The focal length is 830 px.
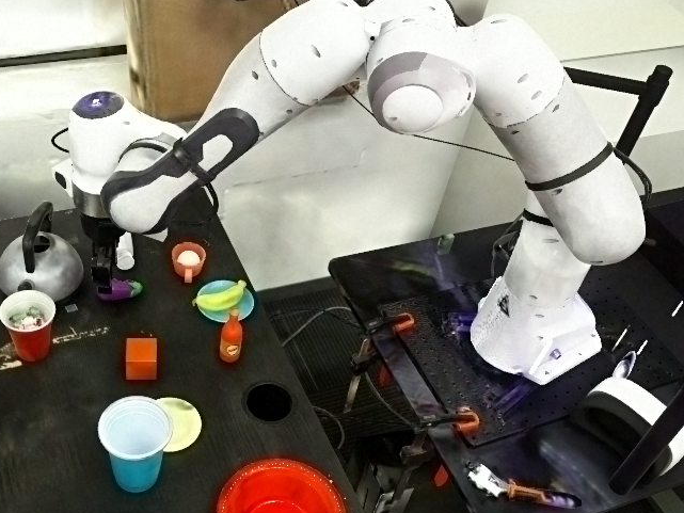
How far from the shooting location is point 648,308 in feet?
5.220

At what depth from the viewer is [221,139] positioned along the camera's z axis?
1.017 m

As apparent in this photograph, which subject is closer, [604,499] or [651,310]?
[604,499]

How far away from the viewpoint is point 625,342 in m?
1.498

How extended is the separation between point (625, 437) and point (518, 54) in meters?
0.671

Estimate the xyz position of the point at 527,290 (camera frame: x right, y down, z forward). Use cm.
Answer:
(27.5, 5.1, 124.9)

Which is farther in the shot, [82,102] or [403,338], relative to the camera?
[403,338]

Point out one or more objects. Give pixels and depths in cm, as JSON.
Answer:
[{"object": "red cup", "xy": [35, 348], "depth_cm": 124.7}, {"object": "silver kettle", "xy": [42, 268], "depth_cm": 131.6}]

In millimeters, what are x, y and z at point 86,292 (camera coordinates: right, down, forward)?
(-436, 62, 1395)

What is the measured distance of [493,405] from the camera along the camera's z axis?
1.322m

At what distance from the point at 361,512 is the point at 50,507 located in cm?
43.8

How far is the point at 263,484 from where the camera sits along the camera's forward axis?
1.167 m

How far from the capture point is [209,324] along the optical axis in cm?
139.3

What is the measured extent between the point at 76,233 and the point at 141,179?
1.618 ft

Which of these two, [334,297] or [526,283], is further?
[334,297]

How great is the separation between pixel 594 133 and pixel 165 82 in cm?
97.1

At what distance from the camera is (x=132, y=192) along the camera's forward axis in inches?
41.85

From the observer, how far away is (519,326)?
1296 mm
